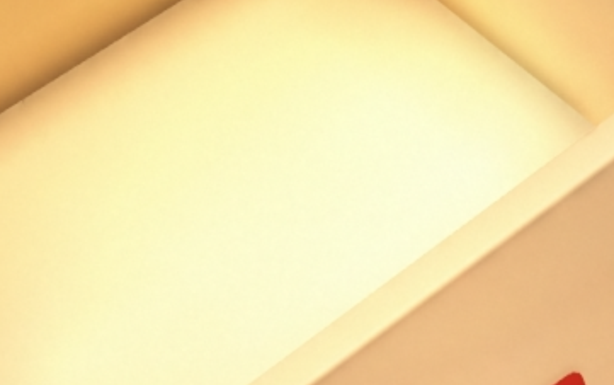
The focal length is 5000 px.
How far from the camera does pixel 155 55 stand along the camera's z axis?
0.616 meters

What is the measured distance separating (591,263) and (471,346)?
0.015 m

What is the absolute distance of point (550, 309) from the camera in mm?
501

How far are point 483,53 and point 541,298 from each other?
10.3 cm

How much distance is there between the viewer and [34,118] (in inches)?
24.20

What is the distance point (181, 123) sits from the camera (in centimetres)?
60.6

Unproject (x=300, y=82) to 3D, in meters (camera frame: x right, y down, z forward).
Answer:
(-0.001, -0.013, 0.605)

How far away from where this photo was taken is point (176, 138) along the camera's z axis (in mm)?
604

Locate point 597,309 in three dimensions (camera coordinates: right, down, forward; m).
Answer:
(0.029, 0.012, 0.505)

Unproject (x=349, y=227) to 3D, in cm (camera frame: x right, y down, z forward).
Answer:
(0.5, 0.4, 58.5)

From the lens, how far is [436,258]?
0.493 m

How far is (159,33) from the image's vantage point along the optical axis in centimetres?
61.9

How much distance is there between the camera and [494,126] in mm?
590

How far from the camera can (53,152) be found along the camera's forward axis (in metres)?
0.609
